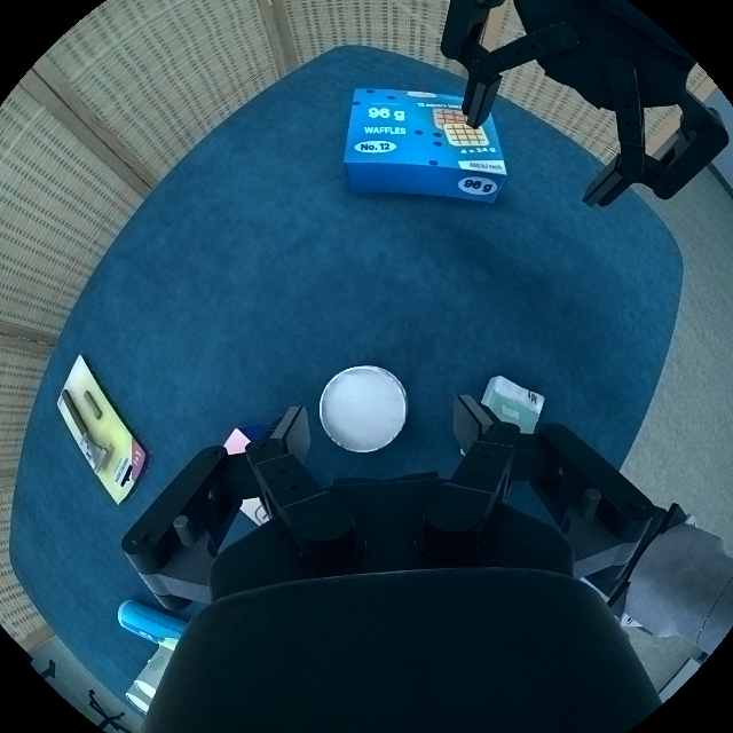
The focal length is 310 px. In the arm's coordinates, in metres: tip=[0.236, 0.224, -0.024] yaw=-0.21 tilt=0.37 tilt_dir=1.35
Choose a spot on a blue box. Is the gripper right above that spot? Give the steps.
Blue box: pixel (399, 154)
Where the gripper would land: (380, 415)
Offset right in the picture ≈ 0.037 m
Offset up in the picture ≈ 0.238 m
Picture right, in the arm's axes = (cos(yaw), sin(yaw)) = (cos(-0.21), sin(-0.21)) = (0.978, -0.208)
Picture up, in the arm's axes = (-sin(yaw), cos(yaw)) = (0.208, 0.978)
Move = offset right × picture right + offset up × picture up = 0.037 × (0.978, -0.208) + 0.238 × (0.208, 0.978) = (0.086, 0.225) m
New position = tip + move = (0.236, 0.224) + (0.086, 0.225) = (0.322, 0.449) m
Distance to move = √(0.086² + 0.225²) = 0.241 m
Lined up (within 0.02 m)? 0.241 ≥ 0.02, so no
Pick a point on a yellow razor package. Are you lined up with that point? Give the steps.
Yellow razor package: pixel (84, 404)
Where the gripper would land: (380, 415)
Offset right in the picture ≈ -0.373 m
Offset up in the picture ≈ 0.015 m
Picture right, in the arm's axes = (cos(yaw), sin(yaw)) = (cos(-0.21), sin(-0.21)) = (0.978, -0.208)
Picture up, in the arm's axes = (-sin(yaw), cos(yaw)) = (0.208, 0.978)
Move = offset right × picture right + offset up × picture up = -0.373 × (0.978, -0.208) + 0.015 × (0.208, 0.978) = (-0.362, 0.092) m
New position = tip + move = (0.236, 0.224) + (-0.362, 0.092) = (-0.126, 0.316) m
Distance to move = √((-0.362)² + 0.092²) = 0.374 m
Lined up (within 0.02 m)? 0.374 ≥ 0.02, so no
